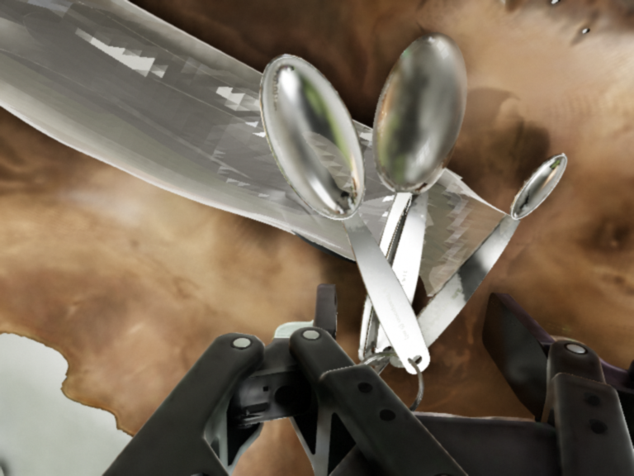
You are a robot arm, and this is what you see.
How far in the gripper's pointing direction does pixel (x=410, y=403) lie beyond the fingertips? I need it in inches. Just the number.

0.3

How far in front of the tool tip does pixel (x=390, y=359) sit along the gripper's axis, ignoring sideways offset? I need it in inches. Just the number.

0.3

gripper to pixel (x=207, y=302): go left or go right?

left

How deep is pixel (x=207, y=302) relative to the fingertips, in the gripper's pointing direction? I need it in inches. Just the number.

0.4

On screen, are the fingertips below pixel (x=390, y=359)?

no

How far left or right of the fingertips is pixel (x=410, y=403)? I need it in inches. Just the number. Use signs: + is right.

+0.2

